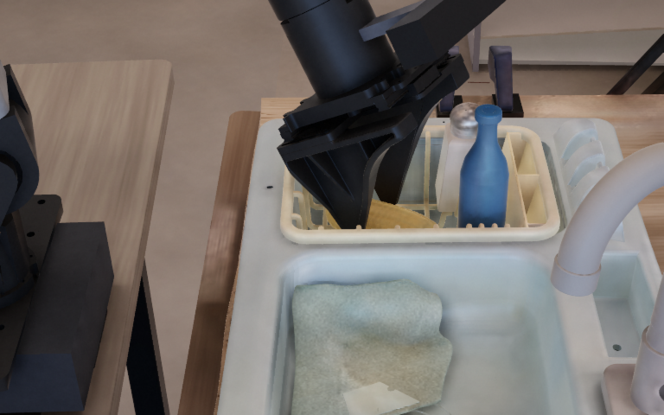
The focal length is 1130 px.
In this image, the depth of the cloth at [347, 336] is roughly 72.7 centimetres.
Going straight from the faucet at [569, 262] to the blue bottle at [487, 154] covers 24.7 centimetres.
The blue clamp at [494, 63] lies at a distance from the yellow dish rack at [523, 195] of about 24.5 centimetres.
From the viewpoint of this photo, the blue clamp at [494, 63] is 99.7 centimetres away.
The z-distance from the camera to the blue bottle at [487, 154] is 72.0 centimetres.
Along the camera's viewing axis, the faucet at [569, 262] is 48.0 centimetres out.
Between pixel [526, 60] and the yellow dish rack at [523, 195], the object deeper in the scene is pixel [526, 60].
Pixel [509, 25] is more remote from the camera than pixel [374, 93] by 175.1 centimetres.
